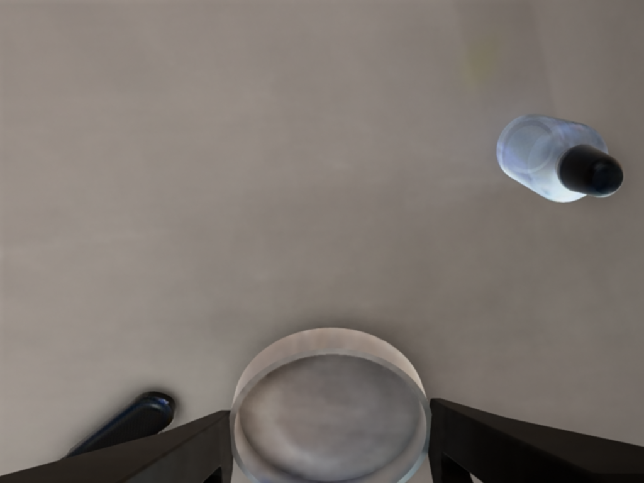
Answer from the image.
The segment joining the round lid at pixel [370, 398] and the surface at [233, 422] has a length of 3cm.
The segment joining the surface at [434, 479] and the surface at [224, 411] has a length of 5cm.
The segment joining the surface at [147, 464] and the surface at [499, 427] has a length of 5cm.
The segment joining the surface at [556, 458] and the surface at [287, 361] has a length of 7cm.
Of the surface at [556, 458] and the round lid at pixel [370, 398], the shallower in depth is the surface at [556, 458].
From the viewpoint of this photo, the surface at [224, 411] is 13cm away.
